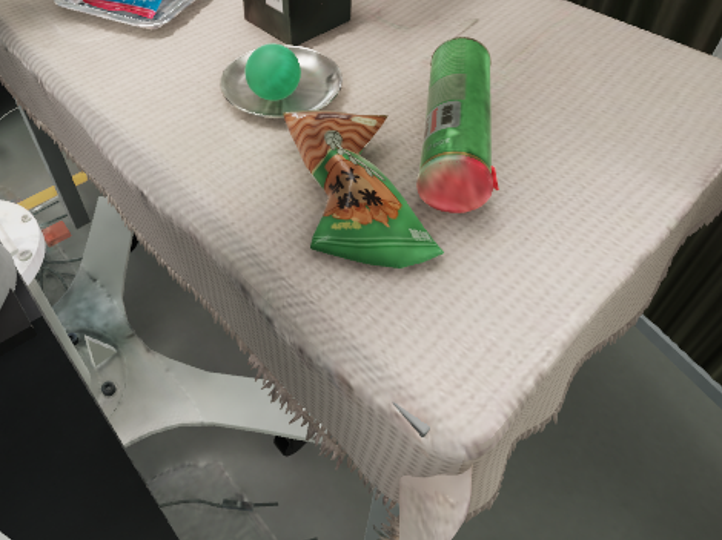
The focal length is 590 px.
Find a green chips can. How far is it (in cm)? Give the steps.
Location: (458, 128)
Edges: (427, 102), (491, 105)
Span in the image = √((491 - 427)² + (105 - 102)²) = 64 px
Physical span ≈ 6.2 cm
Distance from the camera = focal length × physical span / span in the image = 590 × 6.2 / 64 = 57.2 cm
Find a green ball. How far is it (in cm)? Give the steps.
Location: (280, 80)
Edges: (252, 52), (292, 91)
Span in the image = √((292 - 252)² + (91 - 52)²) = 56 px
Physical span ≈ 6.0 cm
Distance from the camera = focal length × physical span / span in the image = 590 × 6.0 / 56 = 63.2 cm
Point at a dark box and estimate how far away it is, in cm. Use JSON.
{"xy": [298, 6], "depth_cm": 72.1}
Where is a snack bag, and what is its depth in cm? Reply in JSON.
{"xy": [349, 227], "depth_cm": 50.4}
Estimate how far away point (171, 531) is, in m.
0.914
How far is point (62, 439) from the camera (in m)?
0.596
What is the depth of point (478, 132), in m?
0.534
